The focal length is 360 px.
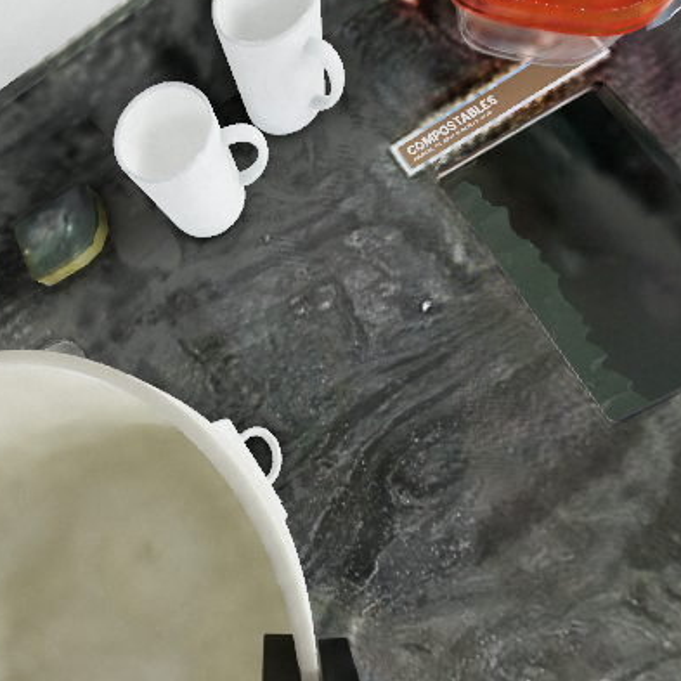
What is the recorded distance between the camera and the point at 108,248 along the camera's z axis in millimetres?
339

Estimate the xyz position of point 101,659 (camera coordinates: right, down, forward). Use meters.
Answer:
(-0.095, 0.126, 0.112)

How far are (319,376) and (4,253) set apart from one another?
36.7cm

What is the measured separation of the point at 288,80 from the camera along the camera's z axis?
0.30m

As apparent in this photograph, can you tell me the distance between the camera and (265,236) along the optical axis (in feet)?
1.11

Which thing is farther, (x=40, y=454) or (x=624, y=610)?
(x=624, y=610)

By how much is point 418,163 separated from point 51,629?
39.3 cm

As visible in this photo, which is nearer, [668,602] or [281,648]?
[281,648]

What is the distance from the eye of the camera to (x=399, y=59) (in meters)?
0.37

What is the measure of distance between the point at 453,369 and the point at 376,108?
0.25 m

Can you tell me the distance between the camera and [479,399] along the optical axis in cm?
30.3

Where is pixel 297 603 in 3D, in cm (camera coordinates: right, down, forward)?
(-1.0, 5.3, 6.5)

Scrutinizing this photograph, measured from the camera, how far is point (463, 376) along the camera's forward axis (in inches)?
12.08

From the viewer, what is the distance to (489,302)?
1.052ft

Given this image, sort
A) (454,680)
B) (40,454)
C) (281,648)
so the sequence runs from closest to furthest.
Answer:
(281,648) < (40,454) < (454,680)

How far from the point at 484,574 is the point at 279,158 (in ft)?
1.28

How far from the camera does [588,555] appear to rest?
0.909 ft
